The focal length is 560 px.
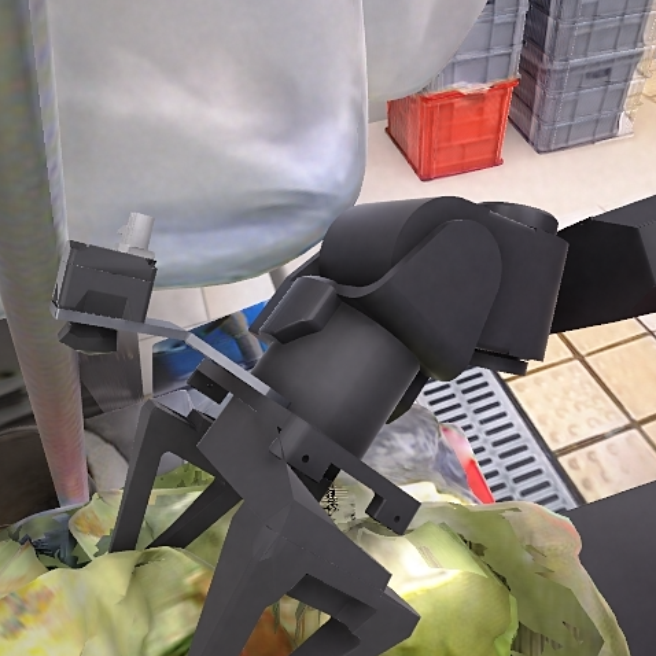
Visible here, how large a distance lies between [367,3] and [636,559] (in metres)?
0.773

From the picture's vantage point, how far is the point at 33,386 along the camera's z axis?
0.303 metres

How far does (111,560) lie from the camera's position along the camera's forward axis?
0.224 m

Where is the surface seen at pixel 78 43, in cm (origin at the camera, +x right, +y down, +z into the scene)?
(-9.1, -10.4, 20.9)

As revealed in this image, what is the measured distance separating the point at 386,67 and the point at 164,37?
17.3cm

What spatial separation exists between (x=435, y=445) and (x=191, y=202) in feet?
0.820

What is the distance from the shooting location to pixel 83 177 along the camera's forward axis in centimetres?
23.9

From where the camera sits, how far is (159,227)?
0.876ft

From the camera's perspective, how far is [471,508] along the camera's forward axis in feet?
0.918

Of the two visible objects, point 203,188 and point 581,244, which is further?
point 581,244

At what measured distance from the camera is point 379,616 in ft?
0.536

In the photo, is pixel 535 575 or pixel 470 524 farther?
pixel 470 524

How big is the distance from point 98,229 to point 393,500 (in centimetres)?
17.5

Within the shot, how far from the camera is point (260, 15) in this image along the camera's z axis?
232 mm

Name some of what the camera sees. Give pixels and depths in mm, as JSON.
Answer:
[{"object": "red plastic crate", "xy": [424, 144], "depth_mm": 1796}]

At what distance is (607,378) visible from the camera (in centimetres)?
124.3

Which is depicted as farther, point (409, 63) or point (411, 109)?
point (411, 109)

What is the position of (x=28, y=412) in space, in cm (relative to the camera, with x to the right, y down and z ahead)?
(-49.6, 14.0, 97.1)
